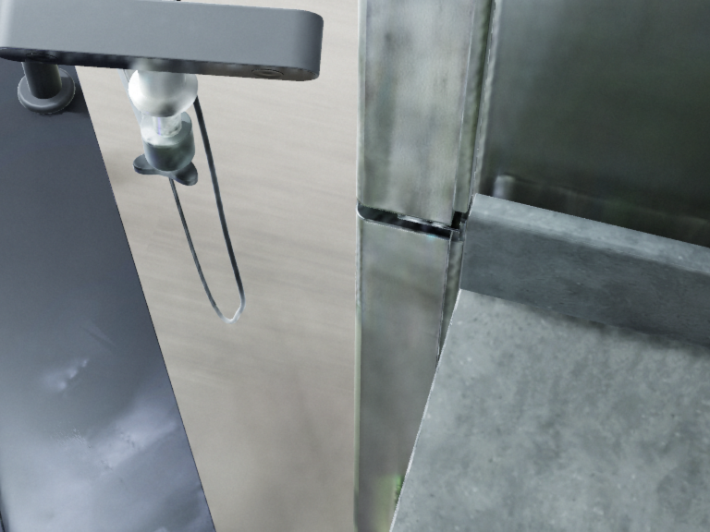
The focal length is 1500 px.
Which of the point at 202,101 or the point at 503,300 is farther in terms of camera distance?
the point at 202,101

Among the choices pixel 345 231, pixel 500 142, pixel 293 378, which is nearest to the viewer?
pixel 500 142

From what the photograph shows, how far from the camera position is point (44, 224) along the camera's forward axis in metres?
1.288

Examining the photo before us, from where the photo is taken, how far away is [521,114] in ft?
3.401

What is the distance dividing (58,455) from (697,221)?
519 millimetres

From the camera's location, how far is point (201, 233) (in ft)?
7.332

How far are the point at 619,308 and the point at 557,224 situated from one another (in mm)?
94

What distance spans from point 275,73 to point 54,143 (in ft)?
1.958

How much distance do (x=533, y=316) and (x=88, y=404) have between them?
0.360 meters

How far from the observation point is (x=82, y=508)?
1144mm

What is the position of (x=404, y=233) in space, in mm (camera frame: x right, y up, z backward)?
(40, 26, -1195)

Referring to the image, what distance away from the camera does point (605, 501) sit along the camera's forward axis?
1066 mm

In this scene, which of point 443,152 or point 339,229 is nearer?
point 443,152

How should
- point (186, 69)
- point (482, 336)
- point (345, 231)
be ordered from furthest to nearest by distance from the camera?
point (345, 231) → point (482, 336) → point (186, 69)

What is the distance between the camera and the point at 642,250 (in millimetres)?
1064

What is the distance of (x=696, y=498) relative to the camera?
1068mm

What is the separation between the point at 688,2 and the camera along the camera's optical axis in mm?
908

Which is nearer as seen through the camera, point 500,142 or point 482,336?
point 500,142

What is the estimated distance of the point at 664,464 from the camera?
1083mm

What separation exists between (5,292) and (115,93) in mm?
1172

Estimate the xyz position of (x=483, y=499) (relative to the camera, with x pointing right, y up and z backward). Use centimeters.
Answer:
(9.1, -16.6, -106.7)

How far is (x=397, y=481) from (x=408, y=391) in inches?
8.01

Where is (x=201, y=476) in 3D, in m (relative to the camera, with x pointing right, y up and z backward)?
(-0.208, -0.284, -2.018)
